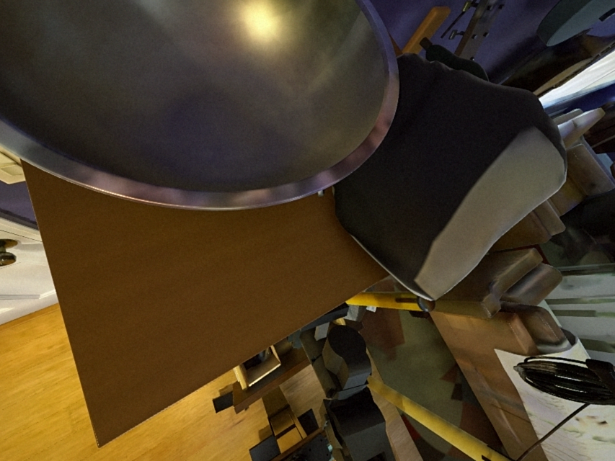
Q1. Please report the distance between the lens and the yellow pole seen at (456, 434).
1. 60.4 cm 2. 29.1 cm 3. 87.1 cm 4. 41.9 cm
A1. 3

Q2. Is point (233, 459) less than 270 cm away from where the picture was taken?
1. No 2. Yes
A2. 2

Q3. 10 cm — is point (339, 272) closer than that to the camera?
1. Yes 2. No
A3. 2

Q4. Which is the closer of the two, point (474, 369) or point (301, 21)?
1. point (474, 369) 2. point (301, 21)
A4. 2

Q5. Give me the direct distance from the yellow pole seen at (456, 434) to point (54, 1).
1. 393.0 cm 2. 672.2 cm 3. 134.3 cm 4. 229.7 cm
A5. 3

Q6. Need depth of point (473, 298) from the camera.
1. 351.9 cm 2. 142.8 cm 3. 90.9 cm 4. 224.1 cm
A6. 2

Q7. So how far is point (319, 79) from point (473, 298)?
1. 345.4 cm 2. 115.8 cm 3. 239.9 cm 4. 166.7 cm
A7. 4

Q8. From where this photo was taken, how far away is point (54, 1)?
1. 9.6 cm 2. 18.5 cm
A8. 1

